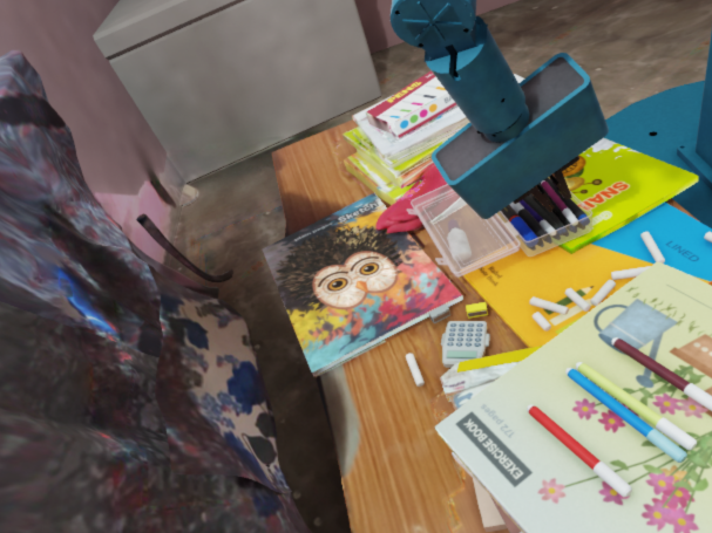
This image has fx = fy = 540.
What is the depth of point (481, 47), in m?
0.38
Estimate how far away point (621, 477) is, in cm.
35.6
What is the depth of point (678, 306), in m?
0.43
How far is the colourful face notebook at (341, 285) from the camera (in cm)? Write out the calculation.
Actual size ~ 18.9 cm
Edges: (287, 313), (418, 246)
Apparent size = sqrt((418 - 287)**2 + (313 - 246)**2) = 147 px
Distance from the camera = focal length * actual size / apparent size = 540 * 18.9 / 147 = 69.4 cm
